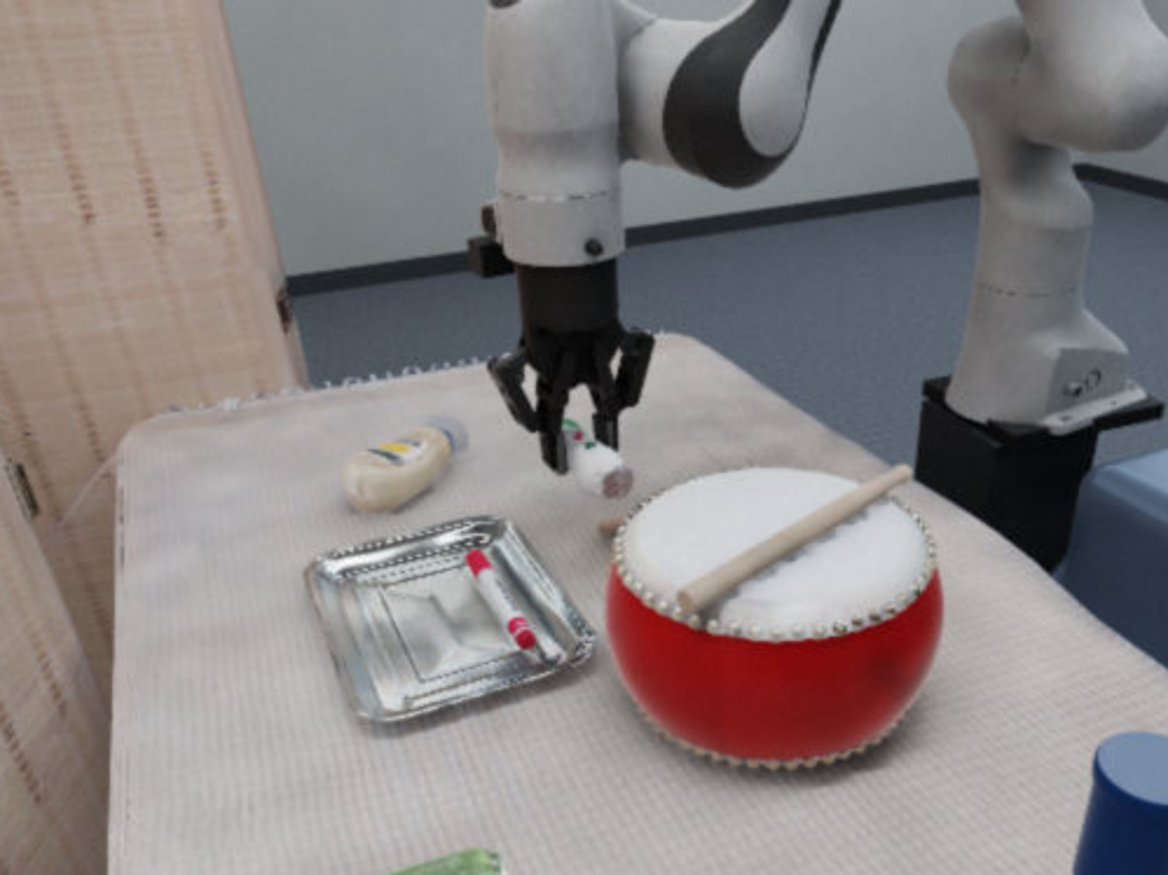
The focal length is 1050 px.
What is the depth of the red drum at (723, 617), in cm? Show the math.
True size ≈ 22.4 cm
Opposite edges: (604, 617), (942, 617)
Size in the image = 942 - 604 = 338 px
Depth = focal length * true size / size in the image = 1050 * 22.4 / 338 = 69.6 cm
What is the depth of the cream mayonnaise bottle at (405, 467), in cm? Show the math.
True size ≈ 11.9 cm
Opposite edges: (346, 493), (451, 447)
Size in the image = sqrt((451 - 346)^2 + (493 - 447)^2) = 115 px
Depth = focal length * true size / size in the image = 1050 * 11.9 / 115 = 108.7 cm
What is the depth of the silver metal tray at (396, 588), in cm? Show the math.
True size ≈ 18.7 cm
Opposite edges: (327, 647), (554, 578)
Size in the image = sqrt((554 - 327)^2 + (647 - 578)^2) = 237 px
Depth = focal length * true size / size in the image = 1050 * 18.7 / 237 = 82.8 cm
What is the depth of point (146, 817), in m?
0.68
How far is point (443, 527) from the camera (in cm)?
96.2
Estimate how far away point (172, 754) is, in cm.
73.1
